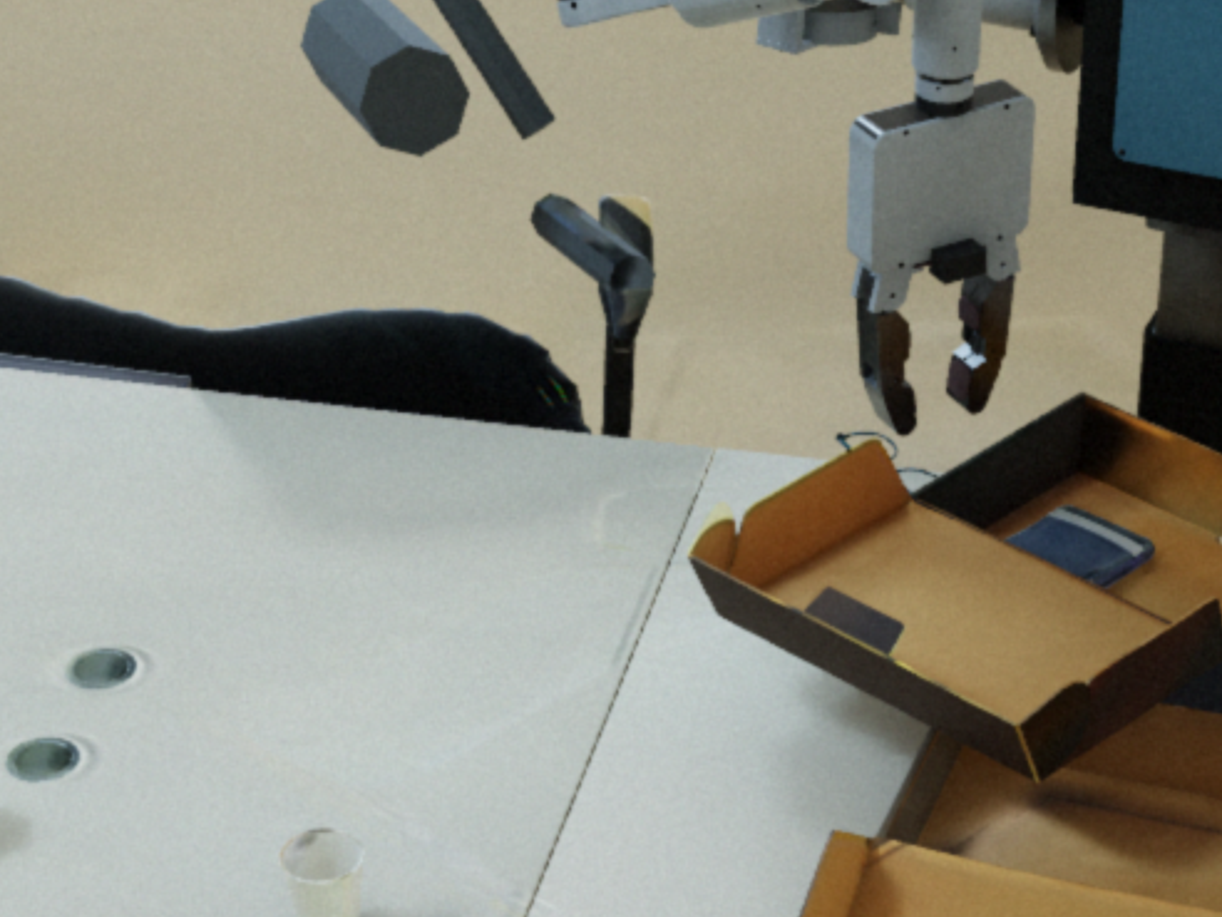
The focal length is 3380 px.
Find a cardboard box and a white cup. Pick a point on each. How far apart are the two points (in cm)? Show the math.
Cardboard box: pixel (1024, 654), depth ≈ 260.6 cm
White cup: pixel (321, 868), depth ≈ 245.5 cm
Difference across the image ≈ 54.5 cm
Depth difference = 260.6 - 245.5 = 15.1 cm
Straight-line distance = √(difference across the image² + depth difference²) = √(54.5² + 15.1²) = 56.6 cm
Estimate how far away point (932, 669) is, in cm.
258.6
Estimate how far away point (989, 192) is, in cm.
276.3
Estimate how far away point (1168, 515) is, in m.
2.91
